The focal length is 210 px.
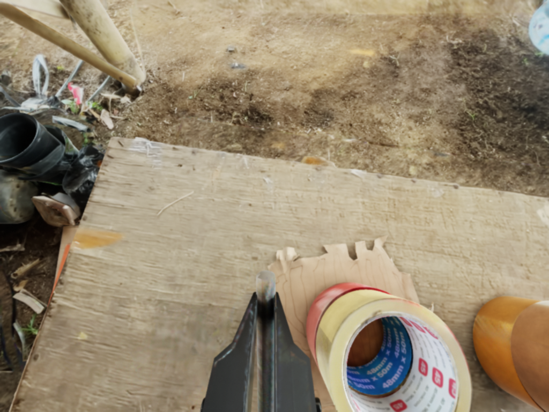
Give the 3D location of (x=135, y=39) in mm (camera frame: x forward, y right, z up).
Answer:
(691, -451, 538)

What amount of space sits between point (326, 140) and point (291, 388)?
1.936 ft

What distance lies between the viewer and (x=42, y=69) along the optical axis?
65.8 centimetres

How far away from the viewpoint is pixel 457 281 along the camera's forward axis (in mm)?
260

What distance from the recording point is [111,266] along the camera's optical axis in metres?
0.259

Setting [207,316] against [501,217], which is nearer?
[207,316]

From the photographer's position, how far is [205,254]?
0.866 feet

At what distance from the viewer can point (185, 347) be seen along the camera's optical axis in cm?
23.9

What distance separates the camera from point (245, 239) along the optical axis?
0.882 feet

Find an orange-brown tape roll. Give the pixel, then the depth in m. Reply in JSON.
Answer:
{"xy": [495, 329], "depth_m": 0.224}

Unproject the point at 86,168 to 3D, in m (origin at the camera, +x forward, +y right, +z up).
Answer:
(0.543, -0.479, 0.095)

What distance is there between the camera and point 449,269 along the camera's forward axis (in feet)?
0.863

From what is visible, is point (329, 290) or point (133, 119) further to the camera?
point (133, 119)

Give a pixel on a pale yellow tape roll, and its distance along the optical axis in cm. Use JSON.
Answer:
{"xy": [438, 353], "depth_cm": 16.1}

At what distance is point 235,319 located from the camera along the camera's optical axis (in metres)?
0.246

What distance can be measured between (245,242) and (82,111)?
71.2cm

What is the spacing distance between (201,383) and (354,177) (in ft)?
0.997

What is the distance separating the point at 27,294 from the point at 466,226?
88.6 cm

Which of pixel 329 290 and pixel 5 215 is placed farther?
pixel 5 215
